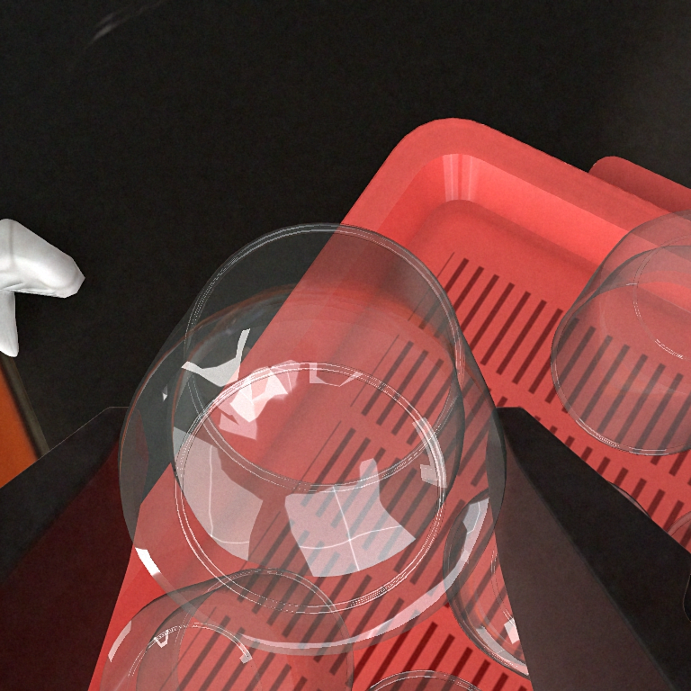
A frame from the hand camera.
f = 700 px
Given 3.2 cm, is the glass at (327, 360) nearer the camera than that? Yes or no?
No
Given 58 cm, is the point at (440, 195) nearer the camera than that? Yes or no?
Yes
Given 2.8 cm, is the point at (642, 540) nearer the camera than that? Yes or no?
No
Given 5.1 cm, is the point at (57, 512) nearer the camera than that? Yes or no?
No
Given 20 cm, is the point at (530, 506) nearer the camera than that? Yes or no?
Yes
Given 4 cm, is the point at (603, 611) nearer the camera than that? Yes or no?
No
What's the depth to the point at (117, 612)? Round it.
20 cm
